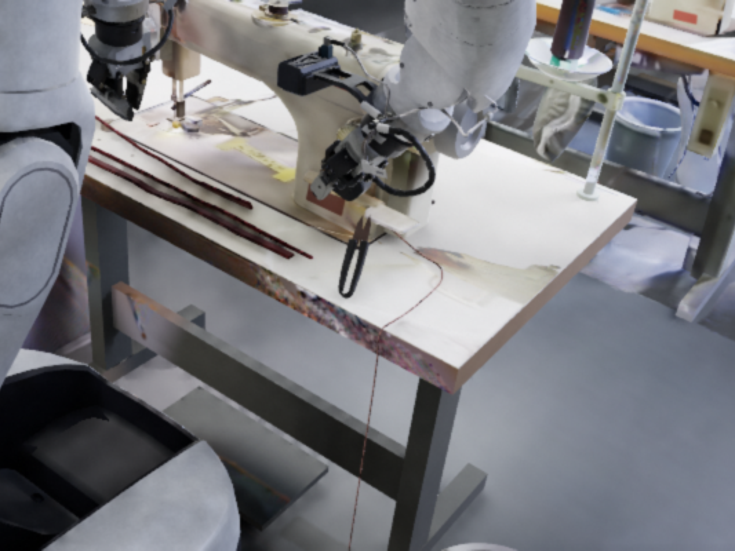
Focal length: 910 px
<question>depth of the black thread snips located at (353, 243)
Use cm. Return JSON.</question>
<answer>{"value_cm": 107.1}</answer>
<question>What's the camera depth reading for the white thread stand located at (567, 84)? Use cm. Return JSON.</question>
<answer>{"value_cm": 127.0}</answer>
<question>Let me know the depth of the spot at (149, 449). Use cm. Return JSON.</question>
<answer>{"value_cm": 145.2}</answer>
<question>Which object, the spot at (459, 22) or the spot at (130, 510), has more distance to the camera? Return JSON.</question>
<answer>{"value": "spot at (130, 510)"}</answer>
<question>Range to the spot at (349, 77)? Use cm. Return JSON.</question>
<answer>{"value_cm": 94.8}</answer>
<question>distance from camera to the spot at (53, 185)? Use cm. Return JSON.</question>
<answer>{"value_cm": 96.1}</answer>
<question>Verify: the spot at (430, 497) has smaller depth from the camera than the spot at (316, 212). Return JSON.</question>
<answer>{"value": false}</answer>
